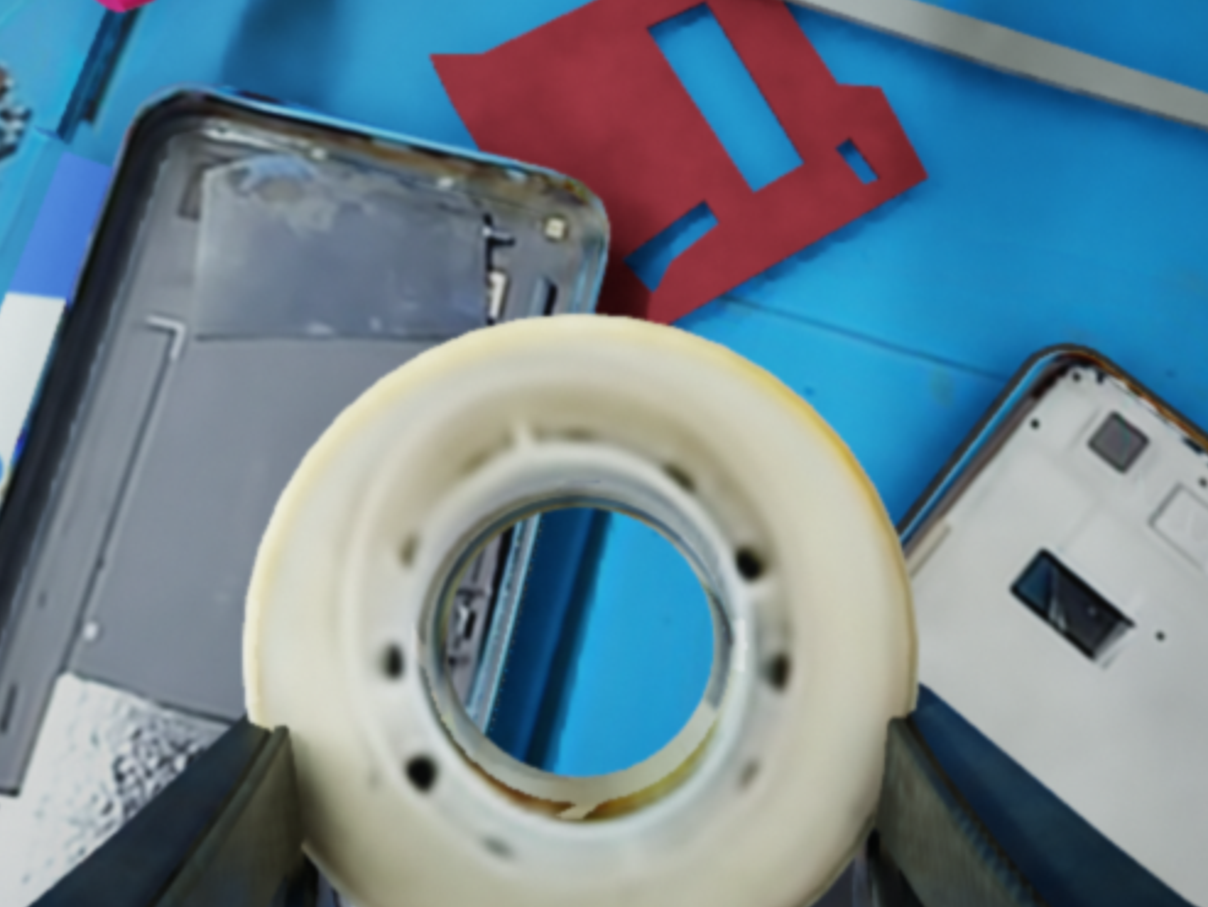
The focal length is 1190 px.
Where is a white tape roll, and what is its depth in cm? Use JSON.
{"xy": [591, 888], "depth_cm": 9.1}
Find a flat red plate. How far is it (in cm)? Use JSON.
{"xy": [589, 123], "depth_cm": 19.5}
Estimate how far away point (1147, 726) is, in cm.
17.2
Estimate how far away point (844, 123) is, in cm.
19.6
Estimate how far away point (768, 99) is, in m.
0.196
